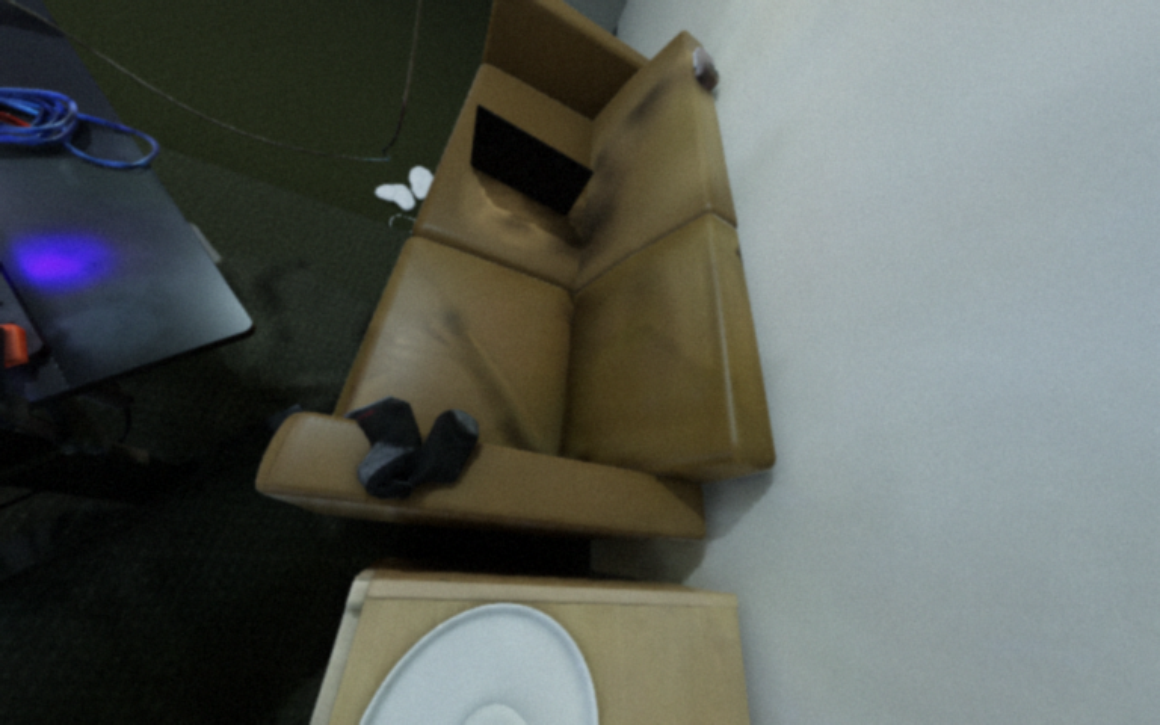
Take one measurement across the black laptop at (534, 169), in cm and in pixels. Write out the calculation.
True size ≈ 32.3 cm
Edges: (474, 134), (579, 195)
Size in pixels = √((579 - 474)² + (195 - 134)²) = 121 px
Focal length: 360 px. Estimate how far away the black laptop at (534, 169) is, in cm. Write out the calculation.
Distance from the camera = focal length × true size / size in pixels = 360 × 32.3 / 121 = 96.1 cm
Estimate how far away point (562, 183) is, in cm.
104.5
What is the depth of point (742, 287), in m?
0.743
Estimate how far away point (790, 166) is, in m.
0.760
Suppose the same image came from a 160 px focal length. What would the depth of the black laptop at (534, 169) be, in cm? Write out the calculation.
Distance from the camera = focal length × true size / size in pixels = 160 × 32.3 / 121 = 42.7 cm
